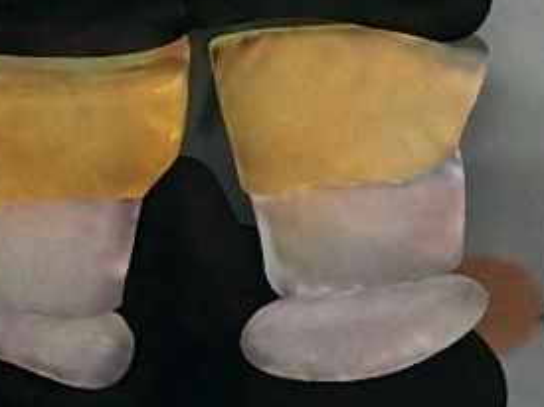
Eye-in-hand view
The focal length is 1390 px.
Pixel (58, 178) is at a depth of 15 cm.
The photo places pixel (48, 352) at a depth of 16 cm.
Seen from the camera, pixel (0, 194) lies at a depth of 16 cm.
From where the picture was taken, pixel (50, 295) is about 16 cm away.
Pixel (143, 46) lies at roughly 15 cm from the camera.
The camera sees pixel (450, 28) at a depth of 16 cm.
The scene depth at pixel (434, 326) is 16 cm.
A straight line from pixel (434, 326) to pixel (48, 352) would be 4 cm long.
